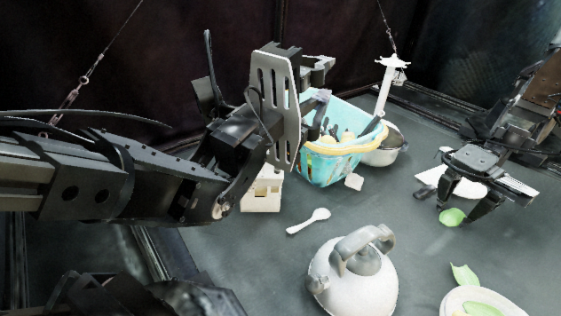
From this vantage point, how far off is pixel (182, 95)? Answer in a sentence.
Along the camera's viewing axis, pixel (182, 95) is 62.9 cm out.

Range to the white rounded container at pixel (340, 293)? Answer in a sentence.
Along the camera's viewing axis, the white rounded container at pixel (340, 293) is 37.9 cm out.

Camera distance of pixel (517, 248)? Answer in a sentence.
Pixel (517, 248) appears at a camera distance of 53.4 cm.

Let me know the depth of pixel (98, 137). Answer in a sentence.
Judging by eye, pixel (98, 137) is 17.5 cm from the camera.

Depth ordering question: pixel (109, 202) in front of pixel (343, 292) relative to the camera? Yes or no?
Yes.

